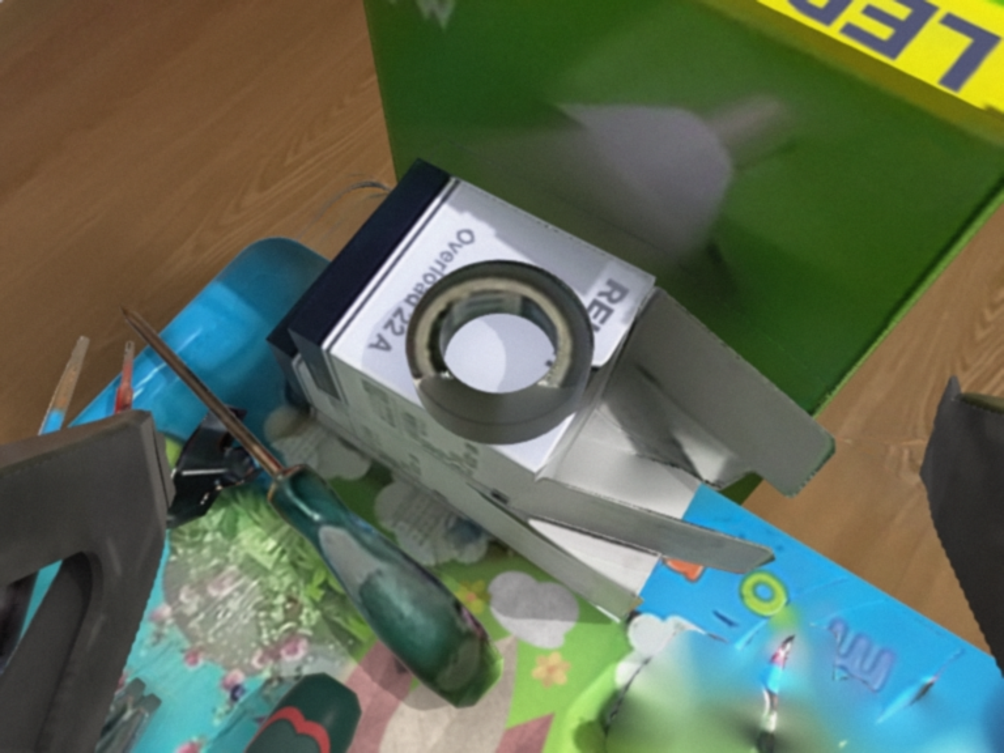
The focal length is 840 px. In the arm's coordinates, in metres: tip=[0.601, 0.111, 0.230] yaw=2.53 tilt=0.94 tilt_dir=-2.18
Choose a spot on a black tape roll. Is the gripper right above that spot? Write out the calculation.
Black tape roll: at (467, 302)
Where the gripper would land: (521, 668)
Offset right in the image ≈ -0.017 m
Offset up in the image ≈ 0.093 m
Image right, in the arm's axes = (cos(yaw), sin(yaw)) = (cos(2.53), sin(2.53)) = (-0.819, 0.574)
Image up, in the arm's axes = (-sin(yaw), cos(yaw)) = (-0.574, -0.819)
Move = offset right × image right + offset up × image up = -0.017 × (-0.819, 0.574) + 0.093 × (-0.574, -0.819) = (-0.039, -0.086) m
Goal = tip + move = (0.601, 0.111) + (-0.039, -0.086) = (0.562, 0.025) m
Distance to move = √((-0.039)² + (-0.086)²) = 0.094 m
Lined up (within 0.02 m)? 0.094 ≥ 0.02, so no
